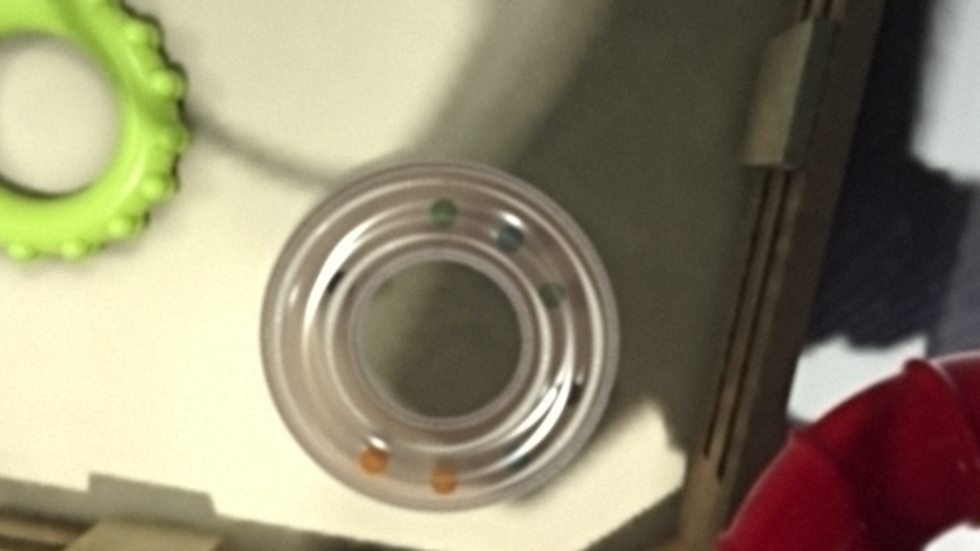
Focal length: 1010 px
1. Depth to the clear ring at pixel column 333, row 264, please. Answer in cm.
22.9
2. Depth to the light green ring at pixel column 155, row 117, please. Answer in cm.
23.2
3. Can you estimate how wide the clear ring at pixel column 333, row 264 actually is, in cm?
8.3
